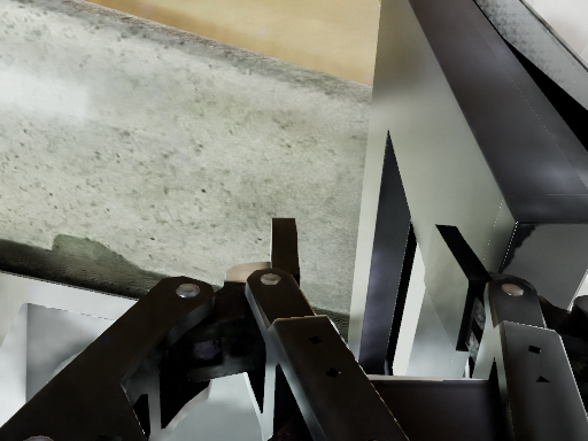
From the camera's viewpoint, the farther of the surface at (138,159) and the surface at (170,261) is the surface at (170,261).
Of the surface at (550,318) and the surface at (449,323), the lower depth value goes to the surface at (550,318).
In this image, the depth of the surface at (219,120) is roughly 43.3 cm.
